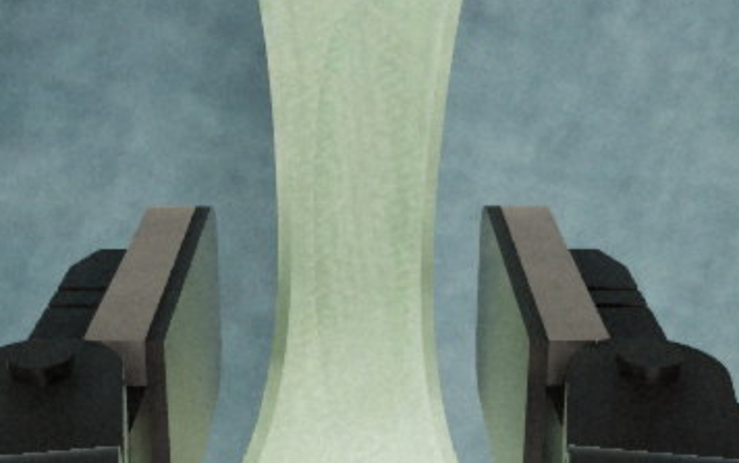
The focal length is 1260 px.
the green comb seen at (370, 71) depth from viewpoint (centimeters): 13.3
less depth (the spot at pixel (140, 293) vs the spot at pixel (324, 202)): spot at pixel (140, 293)
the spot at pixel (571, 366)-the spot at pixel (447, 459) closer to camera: spot at pixel (571, 366)
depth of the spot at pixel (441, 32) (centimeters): 13.2
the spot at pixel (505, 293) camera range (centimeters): 11.7
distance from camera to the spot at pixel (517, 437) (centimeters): 10.9
